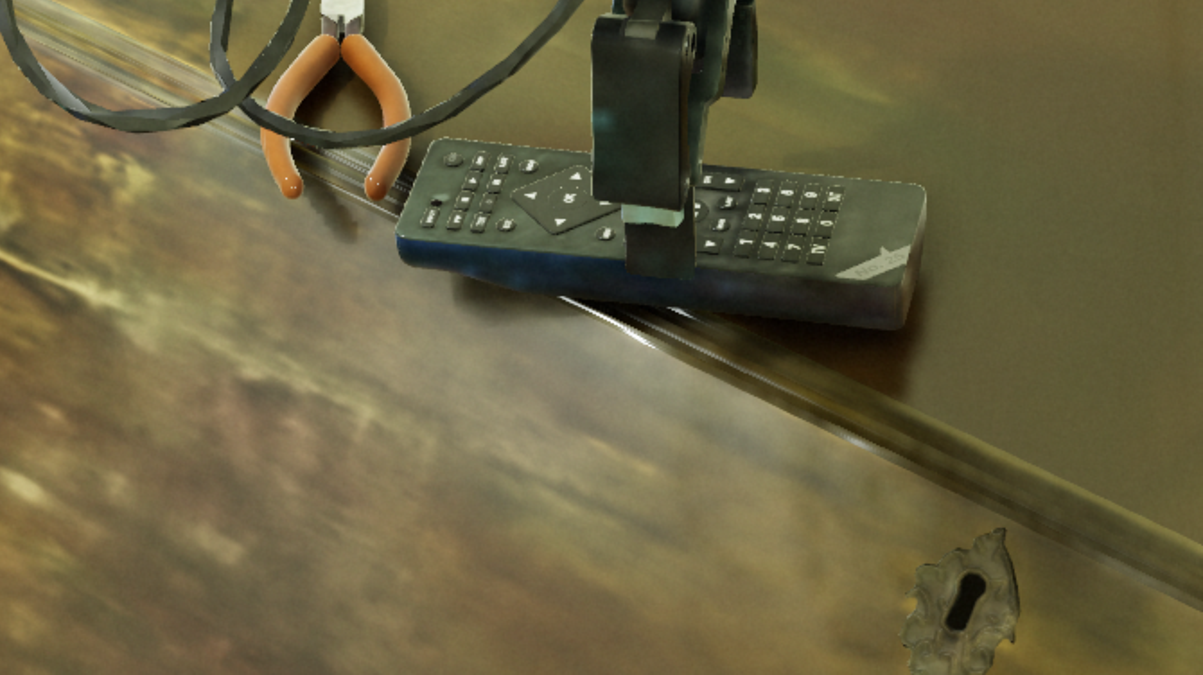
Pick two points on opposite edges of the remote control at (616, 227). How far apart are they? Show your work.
Actual size ≈ 16.3 cm
Endpoints: (406, 206), (921, 259)
Size in pixels = √((921 - 406)² + (259 - 206)²) = 518 px
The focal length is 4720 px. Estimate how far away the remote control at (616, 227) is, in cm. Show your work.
Distance from the camera = focal length · actual size / size in pixels = 4720 · 16.3 / 518 = 148.5 cm
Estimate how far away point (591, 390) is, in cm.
146.6
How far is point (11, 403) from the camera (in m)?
1.570
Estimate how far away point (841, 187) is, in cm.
147.0
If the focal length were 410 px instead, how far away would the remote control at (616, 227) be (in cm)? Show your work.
Distance from the camera = focal length · actual size / size in pixels = 410 · 16.3 / 518 = 12.9 cm
